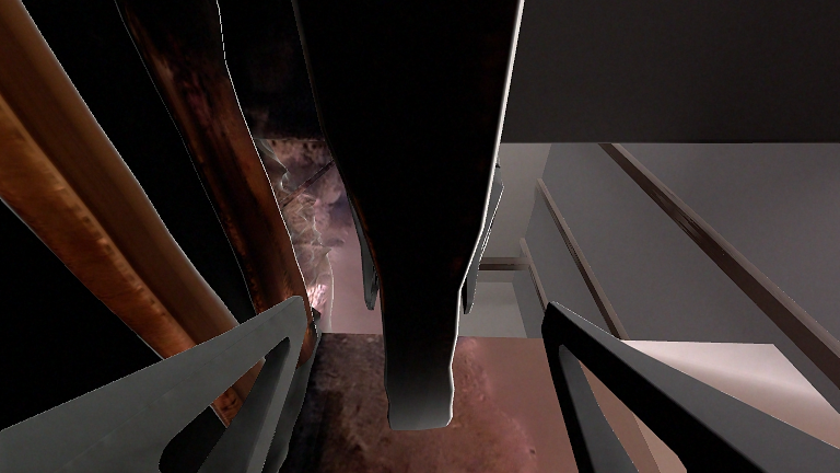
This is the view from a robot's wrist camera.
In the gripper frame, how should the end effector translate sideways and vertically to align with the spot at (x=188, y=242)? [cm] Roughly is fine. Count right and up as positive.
(-20, -5)

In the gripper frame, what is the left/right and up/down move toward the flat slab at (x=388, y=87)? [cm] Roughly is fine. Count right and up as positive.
(-1, 7)

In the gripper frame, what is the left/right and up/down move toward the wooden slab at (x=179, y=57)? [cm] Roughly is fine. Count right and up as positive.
(-18, 9)

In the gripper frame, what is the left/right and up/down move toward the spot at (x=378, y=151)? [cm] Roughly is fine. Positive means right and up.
(-2, 5)

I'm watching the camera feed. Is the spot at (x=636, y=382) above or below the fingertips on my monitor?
below

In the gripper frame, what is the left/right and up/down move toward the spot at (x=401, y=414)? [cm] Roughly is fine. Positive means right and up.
(-2, -19)

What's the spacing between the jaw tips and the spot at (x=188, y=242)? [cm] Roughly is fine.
24

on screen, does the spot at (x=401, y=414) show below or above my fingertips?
below

